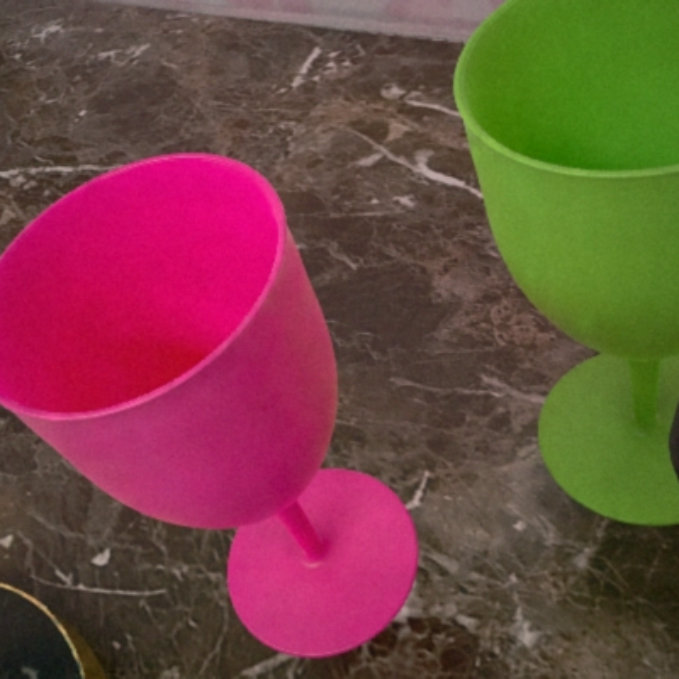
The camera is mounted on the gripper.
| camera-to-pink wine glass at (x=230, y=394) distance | 186 mm. |
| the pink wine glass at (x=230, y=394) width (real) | 69 mm. |
